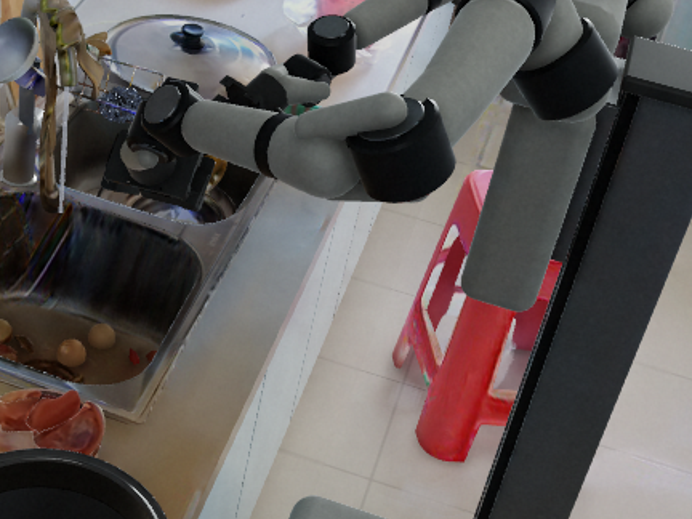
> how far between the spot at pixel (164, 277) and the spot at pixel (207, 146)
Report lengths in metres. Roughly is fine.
~0.7 m
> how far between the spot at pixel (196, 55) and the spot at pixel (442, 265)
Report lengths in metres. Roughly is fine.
~0.8 m
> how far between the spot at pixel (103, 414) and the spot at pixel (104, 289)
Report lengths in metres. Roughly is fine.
~0.5 m
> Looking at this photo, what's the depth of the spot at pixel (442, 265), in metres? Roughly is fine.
~2.9 m
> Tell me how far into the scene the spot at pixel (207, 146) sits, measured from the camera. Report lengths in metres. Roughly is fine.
~1.5 m
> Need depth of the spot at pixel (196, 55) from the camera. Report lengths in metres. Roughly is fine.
~2.4 m
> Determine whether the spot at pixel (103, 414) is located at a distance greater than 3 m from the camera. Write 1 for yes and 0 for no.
0
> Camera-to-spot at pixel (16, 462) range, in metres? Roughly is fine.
~1.5 m
